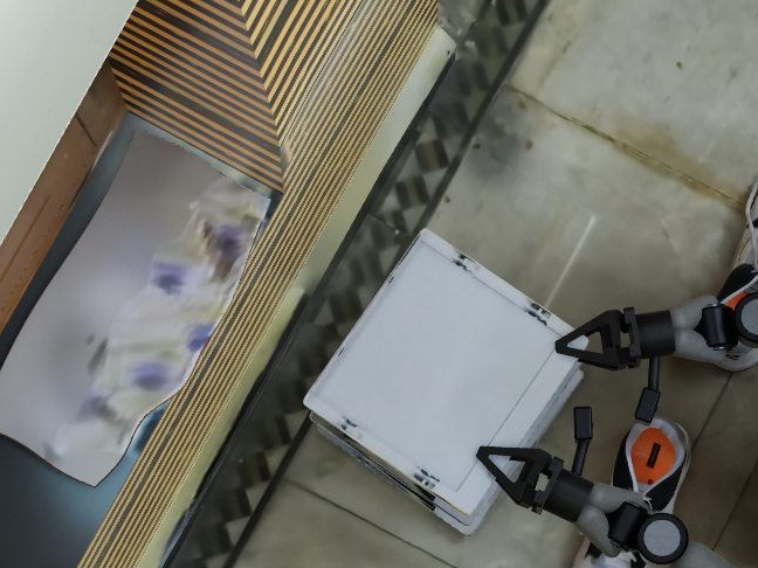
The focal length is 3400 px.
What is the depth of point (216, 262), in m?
3.848
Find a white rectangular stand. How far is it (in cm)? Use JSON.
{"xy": [404, 369], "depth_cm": 419.2}
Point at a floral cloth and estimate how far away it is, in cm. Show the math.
Location: (151, 293)
Opposite edges: (43, 460), (213, 167)
Apparent size = √((213 − 43)² + (460 − 167)²) = 339 px
Actual size ≈ 38.3 cm
Distance from the camera = focal length × actual size ÷ apparent size = 3400 × 38.3 ÷ 339 = 384.1 cm
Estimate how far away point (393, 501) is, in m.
4.509
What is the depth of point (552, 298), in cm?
455.3
